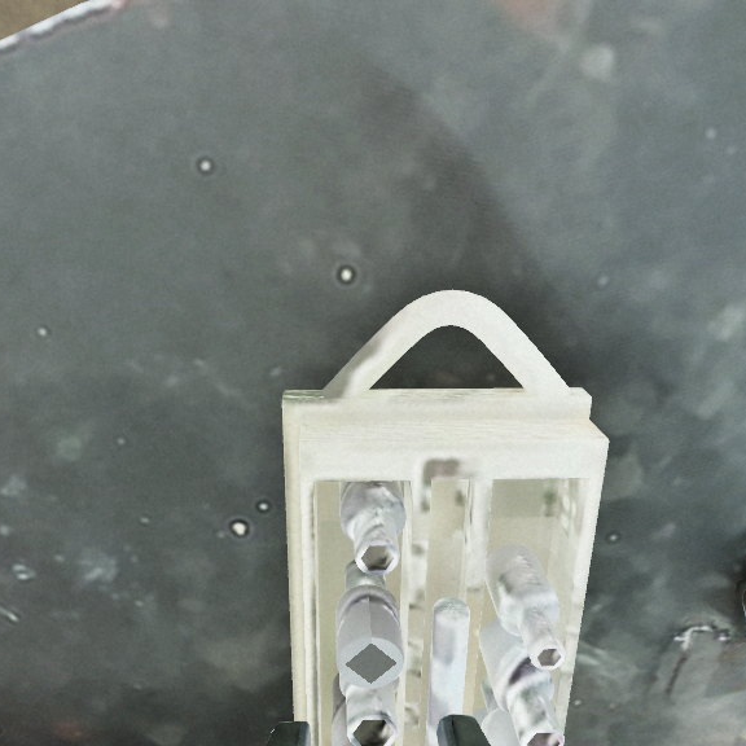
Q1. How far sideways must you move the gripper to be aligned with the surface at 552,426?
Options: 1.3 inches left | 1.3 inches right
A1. 1.3 inches right

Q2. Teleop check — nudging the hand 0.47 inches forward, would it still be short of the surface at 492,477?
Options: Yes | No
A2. Yes

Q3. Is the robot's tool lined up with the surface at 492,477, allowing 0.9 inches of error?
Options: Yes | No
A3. No

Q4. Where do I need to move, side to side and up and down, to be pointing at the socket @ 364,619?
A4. 0.1 inches left, then 0.2 inches up

